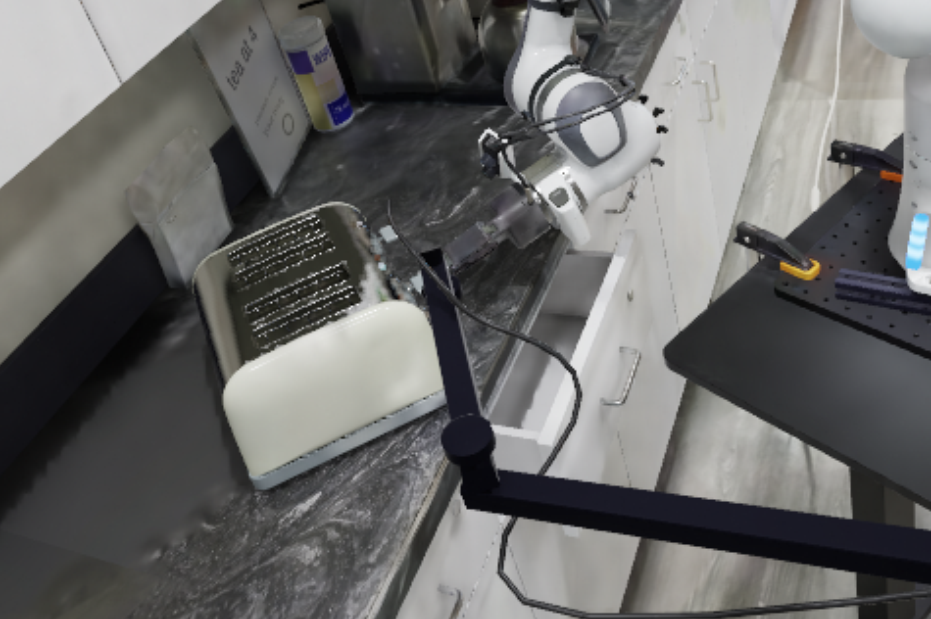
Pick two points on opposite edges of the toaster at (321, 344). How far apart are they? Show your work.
Actual size ≈ 30.0 cm
Edge pixels: (270, 226), (363, 442)
Size in the image = √((363 − 270)² + (442 − 226)²) = 235 px
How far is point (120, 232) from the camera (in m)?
1.49
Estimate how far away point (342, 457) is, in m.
1.15
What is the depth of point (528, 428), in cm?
136.0
